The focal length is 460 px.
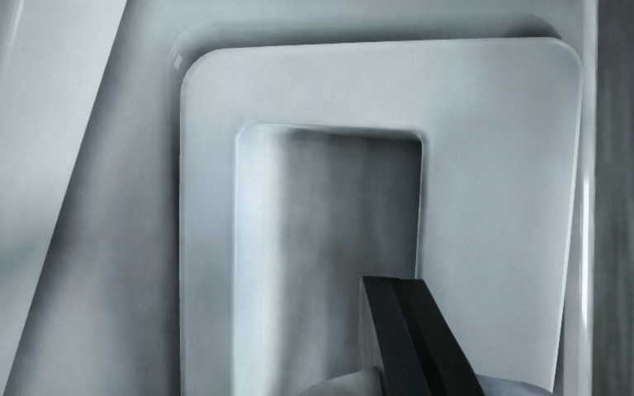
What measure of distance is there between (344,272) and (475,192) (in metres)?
0.047

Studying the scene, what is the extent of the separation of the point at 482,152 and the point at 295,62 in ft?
0.159

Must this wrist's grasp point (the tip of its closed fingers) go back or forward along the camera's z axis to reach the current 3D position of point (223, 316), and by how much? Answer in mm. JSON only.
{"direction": "forward", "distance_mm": 22}

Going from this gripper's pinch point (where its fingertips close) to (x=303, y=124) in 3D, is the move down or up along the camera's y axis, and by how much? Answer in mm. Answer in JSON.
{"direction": "up", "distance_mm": 42}

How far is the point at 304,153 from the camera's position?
0.128 m

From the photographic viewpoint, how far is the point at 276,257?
0.409ft

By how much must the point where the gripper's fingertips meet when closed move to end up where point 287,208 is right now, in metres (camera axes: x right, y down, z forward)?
(-0.022, -0.021, 0.037)

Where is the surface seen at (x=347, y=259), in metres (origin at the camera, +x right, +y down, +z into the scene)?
(0.009, 0.018, 0.136)

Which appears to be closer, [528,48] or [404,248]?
[528,48]

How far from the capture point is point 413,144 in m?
0.131

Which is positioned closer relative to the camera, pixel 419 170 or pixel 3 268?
pixel 3 268

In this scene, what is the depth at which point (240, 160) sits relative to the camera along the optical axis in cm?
10.9

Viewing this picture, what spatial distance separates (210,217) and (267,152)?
0.076ft

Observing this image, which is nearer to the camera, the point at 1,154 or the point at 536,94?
the point at 1,154

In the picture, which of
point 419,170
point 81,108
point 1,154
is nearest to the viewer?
point 1,154

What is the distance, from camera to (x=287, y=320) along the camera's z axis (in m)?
0.131

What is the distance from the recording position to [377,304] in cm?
7.4

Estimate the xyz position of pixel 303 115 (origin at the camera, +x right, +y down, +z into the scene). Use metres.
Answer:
(-0.003, -0.019, 0.106)

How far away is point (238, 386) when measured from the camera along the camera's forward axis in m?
0.116

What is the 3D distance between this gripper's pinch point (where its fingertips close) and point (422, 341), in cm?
2.5

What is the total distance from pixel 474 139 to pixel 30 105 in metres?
0.095

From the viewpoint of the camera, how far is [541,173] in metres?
0.108

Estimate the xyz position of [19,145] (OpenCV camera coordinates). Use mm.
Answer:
(-59, -10, 91)

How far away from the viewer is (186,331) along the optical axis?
0.113m

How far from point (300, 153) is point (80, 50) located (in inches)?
2.29

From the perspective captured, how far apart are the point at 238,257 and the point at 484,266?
59 mm

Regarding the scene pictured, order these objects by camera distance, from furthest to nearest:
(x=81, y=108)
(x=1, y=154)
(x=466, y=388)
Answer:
(x=81, y=108) > (x=1, y=154) > (x=466, y=388)
